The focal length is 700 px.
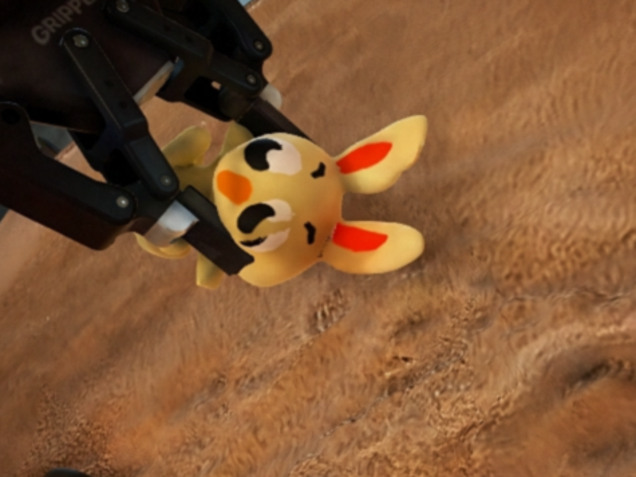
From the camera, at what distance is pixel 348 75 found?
1.434 feet

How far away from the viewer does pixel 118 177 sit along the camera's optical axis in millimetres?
267

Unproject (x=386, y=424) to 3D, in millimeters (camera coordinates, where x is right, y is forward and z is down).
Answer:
(25, 255, 67)

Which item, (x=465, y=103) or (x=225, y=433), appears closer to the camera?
(x=225, y=433)

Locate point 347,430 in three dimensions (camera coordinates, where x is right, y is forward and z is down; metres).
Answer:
(0.011, 0.265, 0.072)

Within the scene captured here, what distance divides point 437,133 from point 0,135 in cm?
20.6

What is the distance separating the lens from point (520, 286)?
0.272 meters

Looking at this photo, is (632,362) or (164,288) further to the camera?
(164,288)

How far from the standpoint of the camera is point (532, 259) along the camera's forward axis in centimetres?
27.3

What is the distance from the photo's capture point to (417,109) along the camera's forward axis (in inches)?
14.73

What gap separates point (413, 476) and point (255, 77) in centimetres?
16.7

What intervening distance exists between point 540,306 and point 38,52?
7.80 inches

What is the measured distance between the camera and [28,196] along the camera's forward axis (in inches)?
9.18

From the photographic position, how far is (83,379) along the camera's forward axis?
405 millimetres

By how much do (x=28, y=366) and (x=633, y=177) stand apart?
367 millimetres

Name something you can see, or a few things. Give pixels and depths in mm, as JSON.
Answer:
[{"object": "yellow toy", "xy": [256, 176], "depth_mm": 259}]

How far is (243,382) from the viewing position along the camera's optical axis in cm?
32.0

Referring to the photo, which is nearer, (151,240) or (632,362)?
(632,362)
